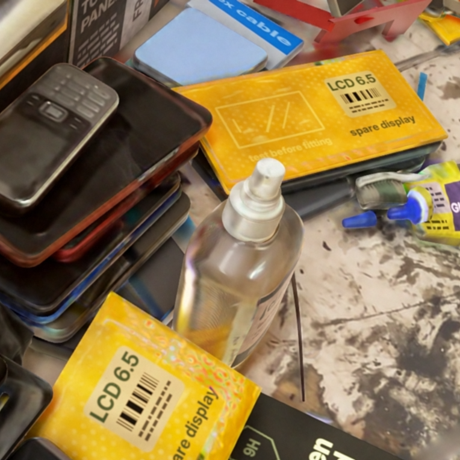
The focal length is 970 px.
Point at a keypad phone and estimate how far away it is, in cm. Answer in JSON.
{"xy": [16, 168], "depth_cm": 48.9}
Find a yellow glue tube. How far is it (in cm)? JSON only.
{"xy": [436, 204], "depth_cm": 60.0}
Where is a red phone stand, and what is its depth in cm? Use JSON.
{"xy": [330, 31], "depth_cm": 66.0}
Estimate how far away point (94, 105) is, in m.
0.533
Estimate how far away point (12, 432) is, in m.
0.428
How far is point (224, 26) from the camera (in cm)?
67.2
